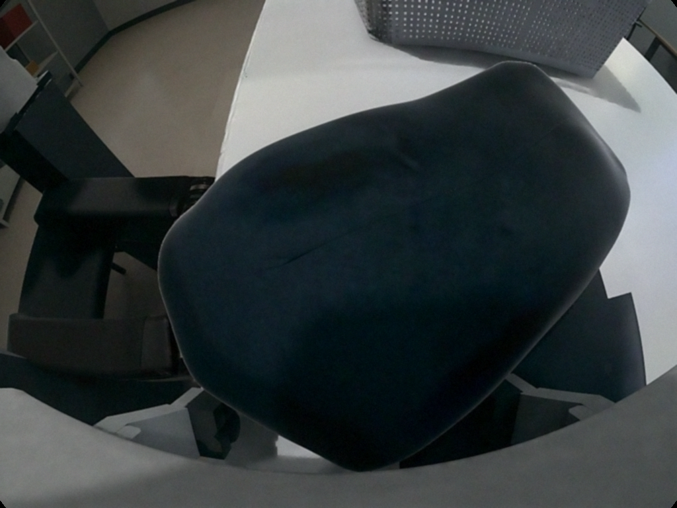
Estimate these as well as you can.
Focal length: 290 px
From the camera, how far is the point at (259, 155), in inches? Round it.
3 inches.
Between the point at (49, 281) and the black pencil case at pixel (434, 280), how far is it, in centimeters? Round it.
84 centimeters.
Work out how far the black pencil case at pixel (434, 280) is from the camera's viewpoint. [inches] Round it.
2 inches.
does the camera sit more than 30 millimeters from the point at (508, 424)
Yes.
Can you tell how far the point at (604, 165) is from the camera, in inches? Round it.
3 inches.
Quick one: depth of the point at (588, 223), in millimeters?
61 millimeters.
